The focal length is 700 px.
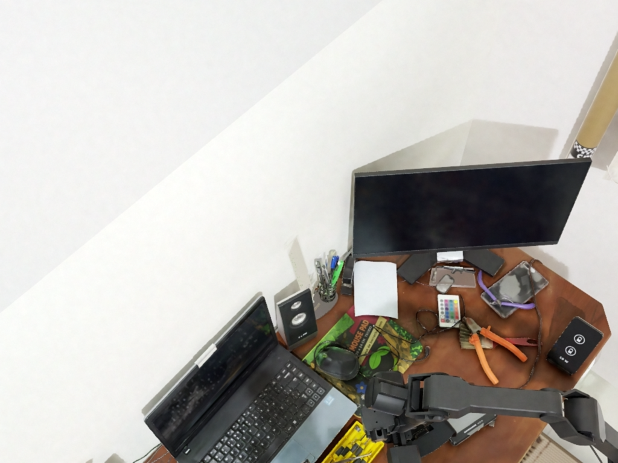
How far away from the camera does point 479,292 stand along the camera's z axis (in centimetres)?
172.1

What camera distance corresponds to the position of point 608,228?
6.124 ft

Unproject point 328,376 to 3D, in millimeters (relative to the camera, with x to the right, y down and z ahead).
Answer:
(45, 332, 1611)

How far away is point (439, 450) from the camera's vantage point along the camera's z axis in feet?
4.995

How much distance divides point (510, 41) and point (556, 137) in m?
0.280

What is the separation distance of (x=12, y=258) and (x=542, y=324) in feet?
4.115

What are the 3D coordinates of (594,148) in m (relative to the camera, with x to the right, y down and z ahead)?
(0.673, -0.196, 1.660)

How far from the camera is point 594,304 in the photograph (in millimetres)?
1701

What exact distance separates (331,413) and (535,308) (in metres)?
0.563

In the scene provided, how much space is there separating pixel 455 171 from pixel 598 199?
57.3cm

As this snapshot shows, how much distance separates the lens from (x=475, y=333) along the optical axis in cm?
163.8

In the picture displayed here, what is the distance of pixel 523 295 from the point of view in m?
1.707

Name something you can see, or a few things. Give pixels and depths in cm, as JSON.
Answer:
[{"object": "black monitor", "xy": [473, 198], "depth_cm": 153.3}, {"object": "small black stapler", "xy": [349, 263], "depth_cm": 172.5}, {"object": "laptop", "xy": [265, 410], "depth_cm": 154.7}, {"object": "black mouse", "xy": [340, 359], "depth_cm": 159.9}, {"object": "black speaker", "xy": [288, 316], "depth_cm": 152.5}, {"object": "pinkish-grey flat rectangle", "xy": [462, 274], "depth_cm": 173.7}]

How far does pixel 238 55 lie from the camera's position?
0.937 meters

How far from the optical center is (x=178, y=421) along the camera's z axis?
4.667 ft

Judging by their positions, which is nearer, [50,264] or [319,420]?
[50,264]

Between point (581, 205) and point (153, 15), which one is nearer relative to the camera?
point (153, 15)

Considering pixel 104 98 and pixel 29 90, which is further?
pixel 104 98
